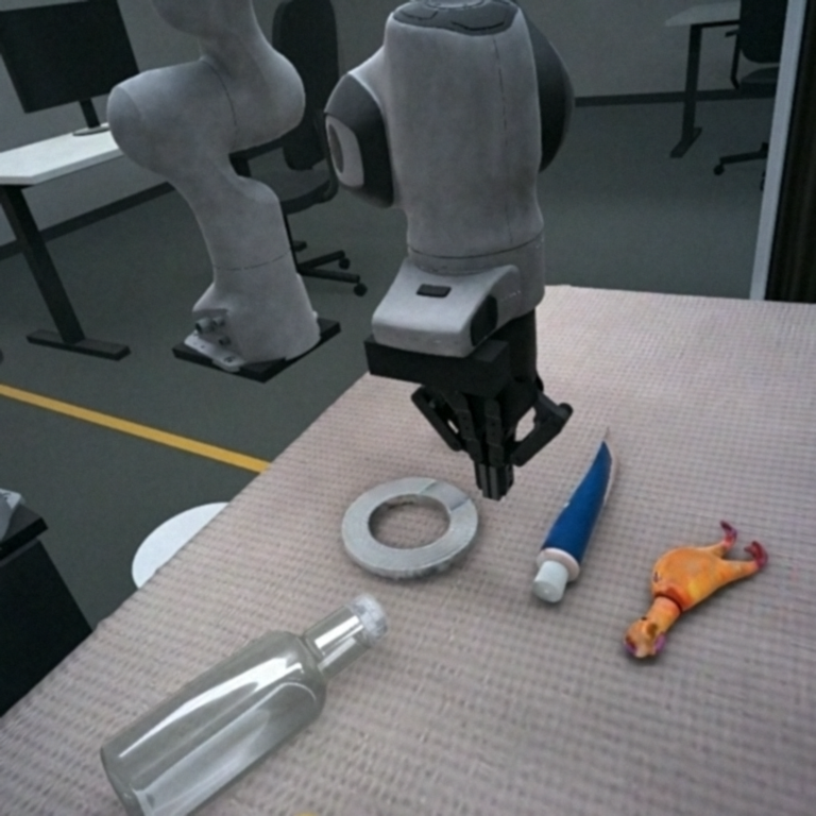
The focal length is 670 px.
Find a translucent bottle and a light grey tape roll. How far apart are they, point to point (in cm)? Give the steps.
Translucent bottle: pixel (291, 693), depth ≈ 46.2 cm
Light grey tape roll: pixel (465, 521), depth ≈ 63.4 cm
Gap in the image plane ≈ 16.1 cm
Depth gap = 63.4 - 46.2 = 17.2 cm
Straight-line distance = sqrt(gap in the image plane^2 + depth gap^2) = sqrt(16.1^2 + 17.2^2) = 23.6 cm
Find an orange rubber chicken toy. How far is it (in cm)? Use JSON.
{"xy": [683, 589], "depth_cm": 51.8}
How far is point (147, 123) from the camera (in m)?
0.763
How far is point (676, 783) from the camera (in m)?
0.425
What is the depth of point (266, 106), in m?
0.839
